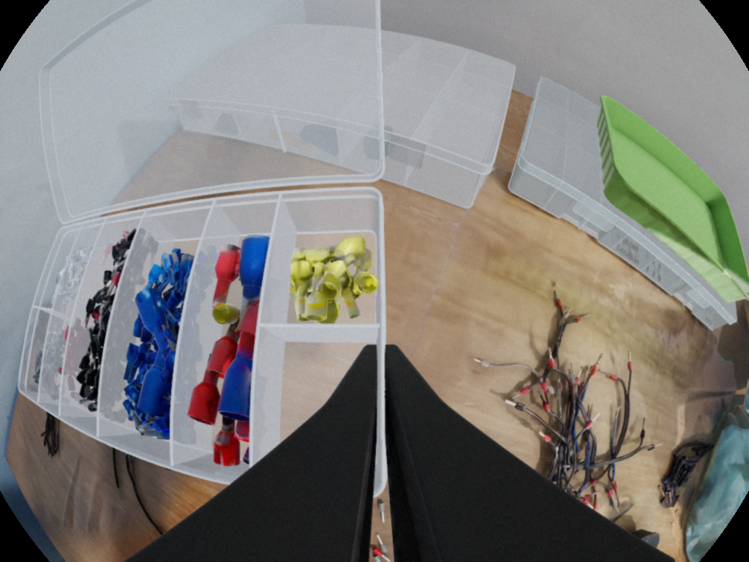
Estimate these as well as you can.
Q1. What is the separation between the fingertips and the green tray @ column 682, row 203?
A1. Around 394 millimetres.

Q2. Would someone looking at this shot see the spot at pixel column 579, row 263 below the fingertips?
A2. No.

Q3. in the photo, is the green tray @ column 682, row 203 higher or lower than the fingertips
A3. Higher.

